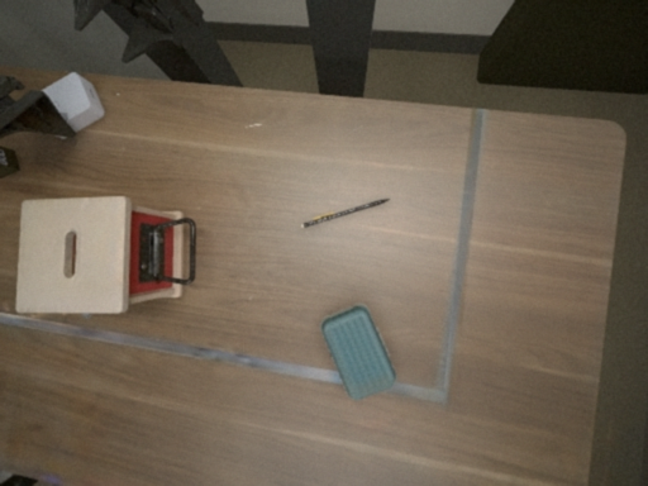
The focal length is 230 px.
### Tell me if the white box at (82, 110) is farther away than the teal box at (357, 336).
yes

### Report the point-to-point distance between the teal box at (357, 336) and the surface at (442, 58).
about 1.581 meters

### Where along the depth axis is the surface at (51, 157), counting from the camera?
about 0.438 meters

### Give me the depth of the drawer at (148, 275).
about 0.344 meters

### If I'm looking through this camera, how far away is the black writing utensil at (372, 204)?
about 0.375 meters

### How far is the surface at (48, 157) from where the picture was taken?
about 0.438 meters

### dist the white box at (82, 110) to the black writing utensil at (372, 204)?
about 0.528 meters

